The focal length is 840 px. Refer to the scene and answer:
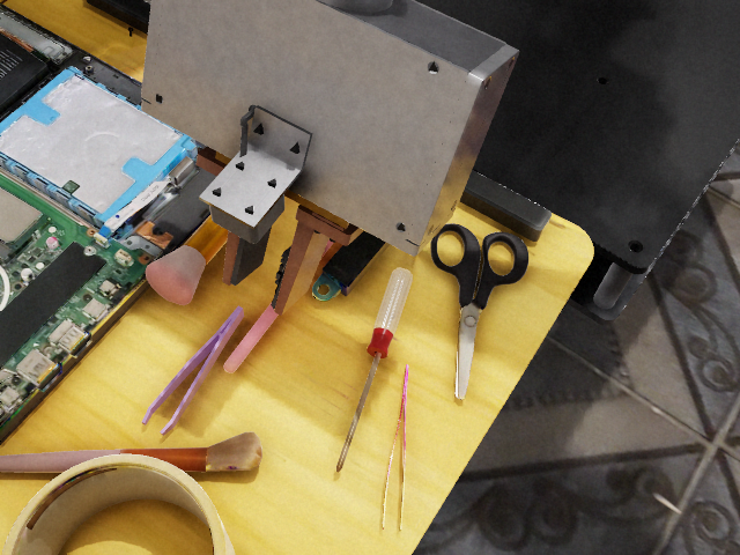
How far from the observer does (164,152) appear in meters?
0.484

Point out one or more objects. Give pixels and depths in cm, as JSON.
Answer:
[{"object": "purple tweezers", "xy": [226, 334], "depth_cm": 43.2}, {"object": "black scissors", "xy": [470, 274], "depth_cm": 46.2}, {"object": "large pink brush", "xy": [185, 268], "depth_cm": 43.2}, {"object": "beige tape roll", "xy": [43, 527], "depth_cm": 35.4}, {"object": "long black bar", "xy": [488, 193], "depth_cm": 48.4}, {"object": "hard drive", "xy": [54, 128], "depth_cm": 48.7}]

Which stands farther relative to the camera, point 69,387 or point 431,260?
point 431,260

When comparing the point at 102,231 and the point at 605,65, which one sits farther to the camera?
the point at 605,65

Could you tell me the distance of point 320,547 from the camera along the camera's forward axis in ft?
1.268

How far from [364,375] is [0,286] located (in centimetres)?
19.4

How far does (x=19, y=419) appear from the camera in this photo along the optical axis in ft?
1.322

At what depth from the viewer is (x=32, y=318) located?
16.72 inches

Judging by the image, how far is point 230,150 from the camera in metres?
0.366

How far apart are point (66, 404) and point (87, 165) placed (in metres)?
0.139

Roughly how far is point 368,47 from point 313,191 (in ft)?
0.226

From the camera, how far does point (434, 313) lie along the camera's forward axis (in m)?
0.455

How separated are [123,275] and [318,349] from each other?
110 mm

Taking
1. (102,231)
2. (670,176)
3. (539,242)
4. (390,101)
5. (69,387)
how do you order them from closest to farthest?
1. (390,101)
2. (69,387)
3. (102,231)
4. (539,242)
5. (670,176)

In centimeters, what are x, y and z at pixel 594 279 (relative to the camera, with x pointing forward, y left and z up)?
(80.1, -21.5, -0.2)

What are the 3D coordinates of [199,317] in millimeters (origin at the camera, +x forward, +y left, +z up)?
(446, 91, -21)

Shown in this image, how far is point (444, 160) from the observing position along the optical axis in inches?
12.60

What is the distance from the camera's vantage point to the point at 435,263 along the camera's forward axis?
0.468 meters
